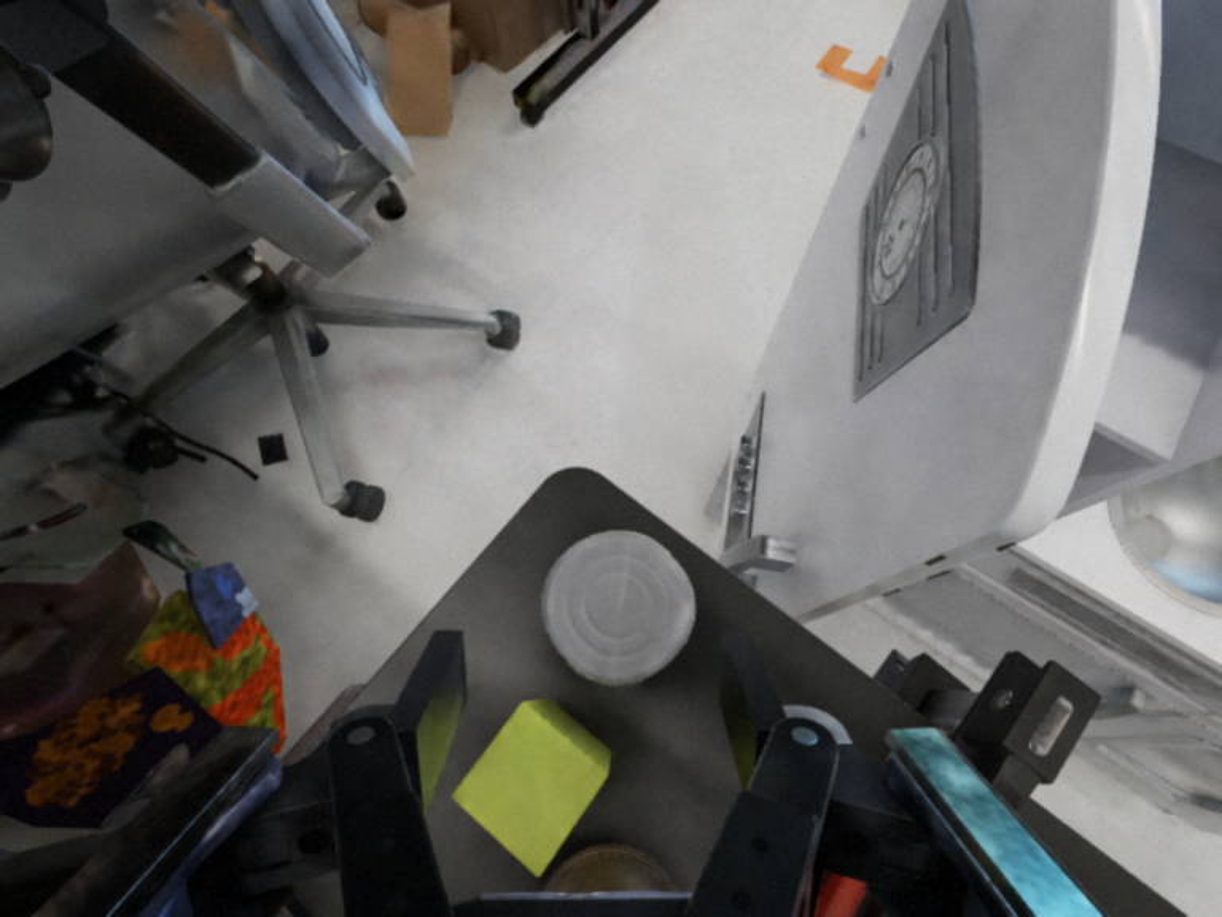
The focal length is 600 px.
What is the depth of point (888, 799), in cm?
10.4
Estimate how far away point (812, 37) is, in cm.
140.1
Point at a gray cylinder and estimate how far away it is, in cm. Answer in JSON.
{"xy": [626, 620], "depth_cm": 17.2}
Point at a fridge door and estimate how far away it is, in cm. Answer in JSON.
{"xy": [937, 409], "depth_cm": 16.7}
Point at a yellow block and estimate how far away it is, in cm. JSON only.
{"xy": [529, 809], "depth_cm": 15.7}
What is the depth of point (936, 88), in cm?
20.7
